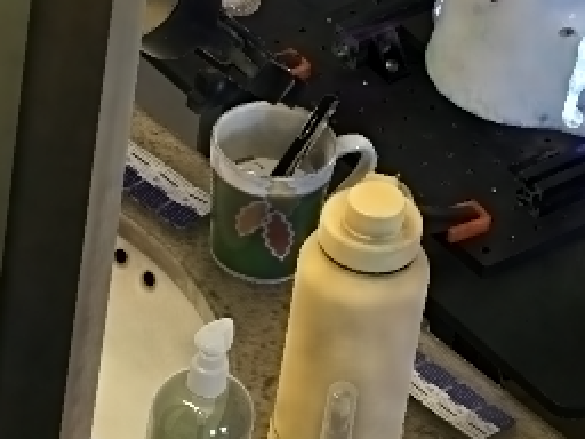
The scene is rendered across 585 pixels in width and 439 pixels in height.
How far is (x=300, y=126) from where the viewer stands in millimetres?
4173

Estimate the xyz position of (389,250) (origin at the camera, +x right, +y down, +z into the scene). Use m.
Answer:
(0.066, 0.021, 3.850)

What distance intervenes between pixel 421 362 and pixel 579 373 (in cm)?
11.9

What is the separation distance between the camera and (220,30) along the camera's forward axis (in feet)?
12.99

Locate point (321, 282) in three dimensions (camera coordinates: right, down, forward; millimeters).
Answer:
(19, 43, 3871)

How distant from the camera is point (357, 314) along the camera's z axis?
3869 mm

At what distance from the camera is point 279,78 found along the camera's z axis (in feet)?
13.07

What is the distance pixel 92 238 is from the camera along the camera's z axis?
3.40 meters

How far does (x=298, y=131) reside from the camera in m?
4.18

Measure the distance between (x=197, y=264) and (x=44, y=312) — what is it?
0.73 metres

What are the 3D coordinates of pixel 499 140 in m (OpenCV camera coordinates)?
(0.157, -0.060, 4.330)

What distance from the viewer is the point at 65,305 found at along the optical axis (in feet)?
11.28

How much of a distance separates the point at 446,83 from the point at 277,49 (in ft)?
0.49

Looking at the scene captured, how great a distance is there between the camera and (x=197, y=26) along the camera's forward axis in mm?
3942

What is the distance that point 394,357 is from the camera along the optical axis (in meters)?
3.90
